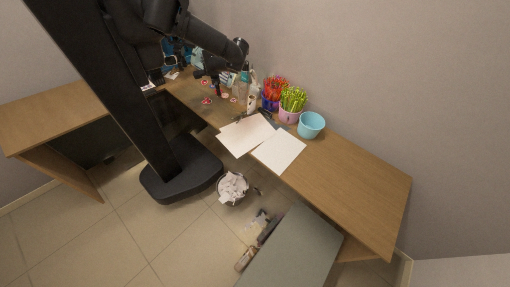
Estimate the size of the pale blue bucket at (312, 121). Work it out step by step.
Physical size ≈ 18.1 cm
Edges: (308, 139), (314, 112)
Size in the image = √((314 - 308)² + (139 - 112)²) = 28 px
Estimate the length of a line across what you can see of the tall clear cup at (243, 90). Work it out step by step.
Physical size ≈ 15.8 cm
Edges: (243, 82), (243, 105)
Size in the image = 105 - 82 = 23 px
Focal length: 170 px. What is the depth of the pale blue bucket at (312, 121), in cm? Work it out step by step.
Depth = focal length × physical size / size in the image = 170 × 18.1 / 28 = 109.9 cm
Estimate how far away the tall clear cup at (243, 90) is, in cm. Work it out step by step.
Depth = focal length × physical size / size in the image = 170 × 15.8 / 23 = 116.8 cm
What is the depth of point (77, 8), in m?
0.522
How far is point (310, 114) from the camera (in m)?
1.104
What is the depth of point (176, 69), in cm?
144.8
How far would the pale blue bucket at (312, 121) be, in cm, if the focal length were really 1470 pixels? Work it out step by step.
Depth = focal length × physical size / size in the image = 1470 × 18.1 / 28 = 950.3 cm
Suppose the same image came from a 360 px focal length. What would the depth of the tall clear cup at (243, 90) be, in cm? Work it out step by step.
Depth = focal length × physical size / size in the image = 360 × 15.8 / 23 = 247.3 cm
